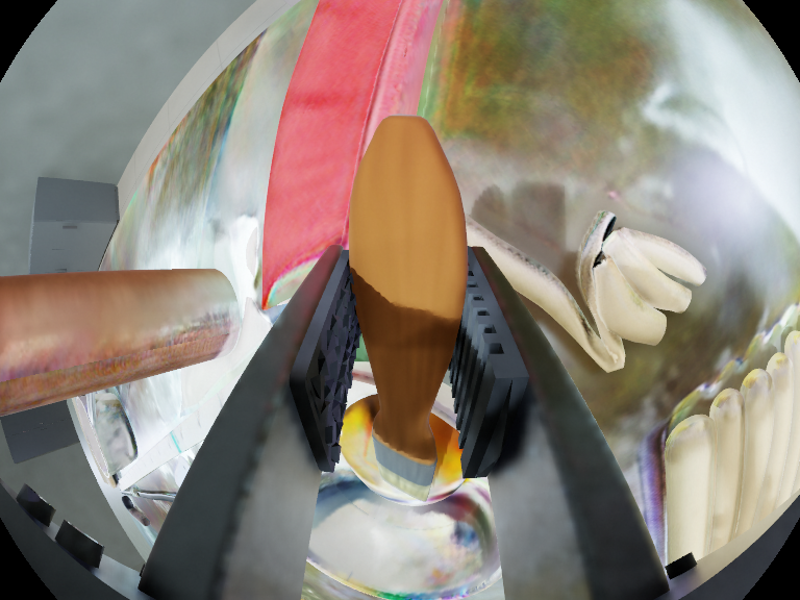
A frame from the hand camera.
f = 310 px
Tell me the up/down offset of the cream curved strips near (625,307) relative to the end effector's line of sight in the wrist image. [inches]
1.2 inches down
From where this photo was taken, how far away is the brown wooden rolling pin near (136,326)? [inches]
5.8 inches
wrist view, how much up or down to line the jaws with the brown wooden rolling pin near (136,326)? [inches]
2.2 inches down
